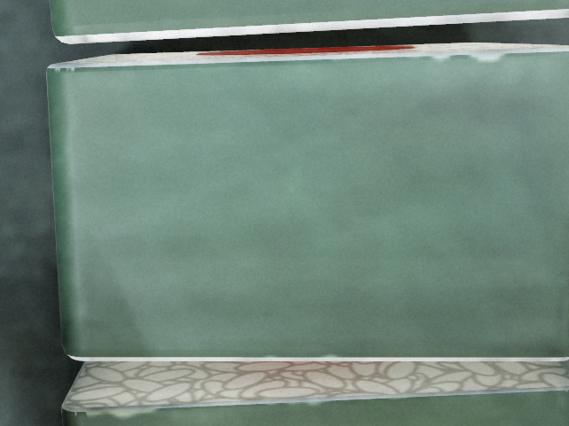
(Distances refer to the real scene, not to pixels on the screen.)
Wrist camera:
<question>Length of the straight line joining point <122, 131> and point <503, 230>? No need to be exact.</question>
<answer>My estimate is 3 cm.</answer>
<question>Depth of the sushi slice at <323, 195> from the viewer? No need to be exact.</question>
<answer>The depth is 6 cm.</answer>
<question>What's the spatial distance between point <427, 159> and point <175, 352>? No need to be exact.</question>
<answer>2 cm or so.</answer>
<question>Point <106, 391> is how far from the camera? No need to be exact.</question>
<answer>It's 7 cm away.</answer>
<question>I want to know how far point <554, 183> is from point <106, 391>. No need to be exact.</question>
<answer>Around 3 cm, point to point.</answer>
<question>What distance is point <503, 230> from the camera at? No need to be exact.</question>
<answer>About 6 cm.</answer>
<question>How far off is point <380, 161> from whoever took this picture? No need to be exact.</question>
<answer>6 cm or so.</answer>
<question>Point <554, 183>: more than 14 cm from the lens or not? Write 1 for yes and 0 for no.</question>
<answer>0</answer>
